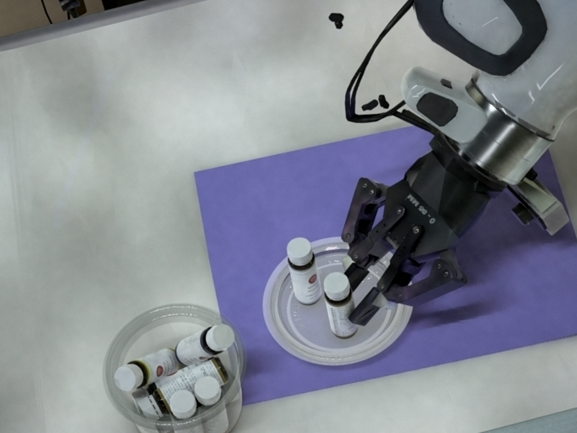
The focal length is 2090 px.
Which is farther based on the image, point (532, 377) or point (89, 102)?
point (89, 102)

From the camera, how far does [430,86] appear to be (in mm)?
1727

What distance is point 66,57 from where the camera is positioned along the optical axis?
81.25 inches

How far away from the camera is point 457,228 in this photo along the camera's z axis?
1.765 meters

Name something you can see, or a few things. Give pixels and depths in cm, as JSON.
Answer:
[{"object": "white bottle", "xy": [334, 311], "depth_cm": 179.8}]

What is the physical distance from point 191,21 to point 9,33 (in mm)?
1026

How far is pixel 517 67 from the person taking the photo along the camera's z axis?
170.9 cm

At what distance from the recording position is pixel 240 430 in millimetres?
1804

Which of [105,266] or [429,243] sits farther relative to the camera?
[105,266]

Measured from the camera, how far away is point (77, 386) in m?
1.848

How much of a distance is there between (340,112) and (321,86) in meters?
0.038

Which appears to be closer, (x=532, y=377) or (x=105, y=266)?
(x=532, y=377)

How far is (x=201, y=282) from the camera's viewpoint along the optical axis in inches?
74.59

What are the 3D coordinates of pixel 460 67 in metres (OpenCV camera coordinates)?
(0.165, -0.142, 2.000)

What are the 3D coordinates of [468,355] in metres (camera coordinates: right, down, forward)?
(0.156, 0.121, 1.817)

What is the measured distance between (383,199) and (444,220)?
0.269ft

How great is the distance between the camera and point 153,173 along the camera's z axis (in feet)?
6.465

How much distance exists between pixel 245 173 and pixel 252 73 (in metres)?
0.121
